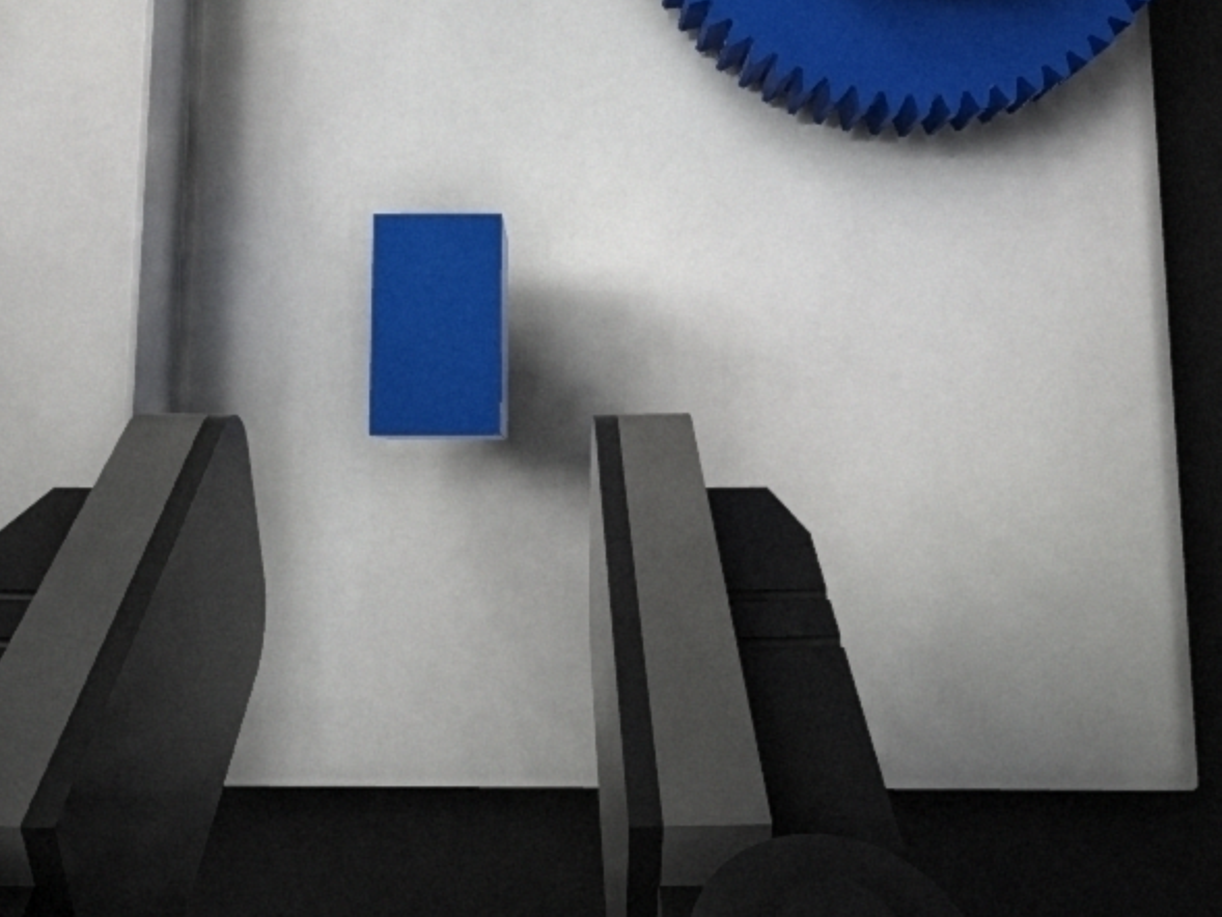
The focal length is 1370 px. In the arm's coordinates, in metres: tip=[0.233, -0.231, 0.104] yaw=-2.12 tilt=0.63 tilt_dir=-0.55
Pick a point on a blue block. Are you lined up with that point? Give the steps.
Blue block: at (413, 322)
Spot straight below the gripper: (468, 538)
Error right in the image ≈ -0.004 m
Error up in the image ≈ 0.021 m
Image right, in the arm's axes = (cos(yaw), sin(yaw)) = (cos(-2.12), sin(-2.12)) = (-0.522, -0.853)
Image up, in the arm's axes = (-sin(yaw), cos(yaw)) = (0.853, -0.522)
Move = error right × image right + error up × image up = -0.004 × (-0.522, -0.853) + 0.021 × (0.853, -0.522) = (0.020, -0.008) m
Target = tip + move = (0.233, -0.231) + (0.020, -0.008) = (0.253, -0.239) m
Length of the move = √(0.020² + (-0.008)²) = 0.022 m
Lined up (within 0.02 m)? 0.022 ≥ 0.02, so no
